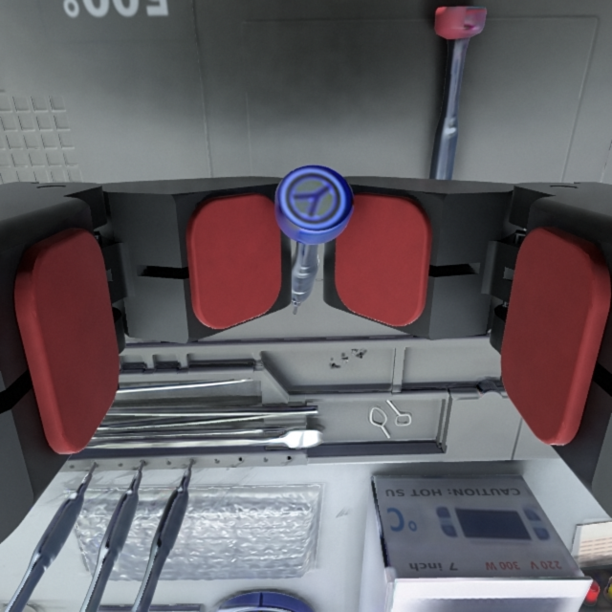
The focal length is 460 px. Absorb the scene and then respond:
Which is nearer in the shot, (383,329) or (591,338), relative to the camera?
(591,338)

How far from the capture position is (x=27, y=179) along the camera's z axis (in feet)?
0.720

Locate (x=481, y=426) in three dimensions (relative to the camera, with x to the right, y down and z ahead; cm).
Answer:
(10.7, 7.4, 27.9)

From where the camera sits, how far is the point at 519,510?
0.286 m

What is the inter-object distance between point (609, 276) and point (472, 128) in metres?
0.174

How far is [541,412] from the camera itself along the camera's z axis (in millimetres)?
76

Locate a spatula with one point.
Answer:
[301, 436]

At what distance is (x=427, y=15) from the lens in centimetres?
19.4

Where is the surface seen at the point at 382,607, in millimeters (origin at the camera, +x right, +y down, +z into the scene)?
(44, 172, 260)

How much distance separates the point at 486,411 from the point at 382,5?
22.0 centimetres

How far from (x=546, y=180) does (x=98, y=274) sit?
0.717 feet

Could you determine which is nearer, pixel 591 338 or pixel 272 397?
pixel 591 338

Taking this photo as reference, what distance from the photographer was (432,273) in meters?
0.116

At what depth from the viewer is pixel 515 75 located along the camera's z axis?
0.669 feet

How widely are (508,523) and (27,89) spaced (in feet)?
1.127

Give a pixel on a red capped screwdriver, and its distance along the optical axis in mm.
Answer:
(472, 20), 178 mm

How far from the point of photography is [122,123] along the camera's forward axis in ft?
0.686

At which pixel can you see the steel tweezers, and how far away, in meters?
(267, 411), 0.267 meters

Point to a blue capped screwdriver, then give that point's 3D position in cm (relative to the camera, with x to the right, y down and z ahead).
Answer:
(303,195), at (-0.1, -2.7, 11.1)

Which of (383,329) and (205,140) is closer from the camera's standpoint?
(205,140)

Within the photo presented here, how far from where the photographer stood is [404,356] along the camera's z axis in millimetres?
267
